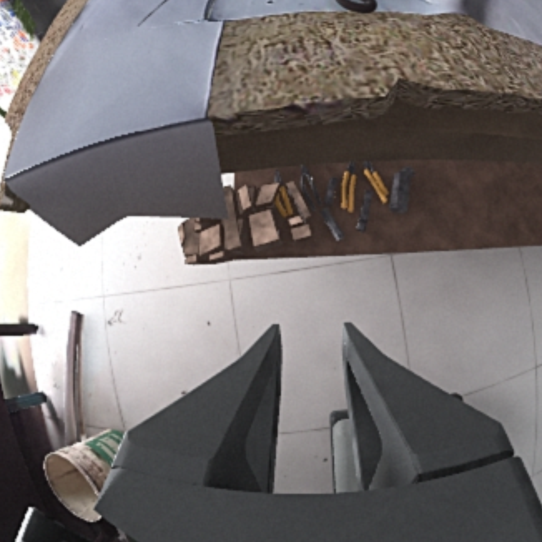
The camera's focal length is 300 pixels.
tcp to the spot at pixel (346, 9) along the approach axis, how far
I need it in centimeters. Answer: approximately 24.4 centimeters
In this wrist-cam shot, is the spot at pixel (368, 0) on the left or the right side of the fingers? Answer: right
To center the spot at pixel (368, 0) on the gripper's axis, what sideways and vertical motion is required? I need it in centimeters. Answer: 6.5 centimeters right and 22.3 centimeters up
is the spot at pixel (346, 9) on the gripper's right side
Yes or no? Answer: yes
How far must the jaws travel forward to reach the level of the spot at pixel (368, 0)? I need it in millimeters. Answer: approximately 244 millimeters
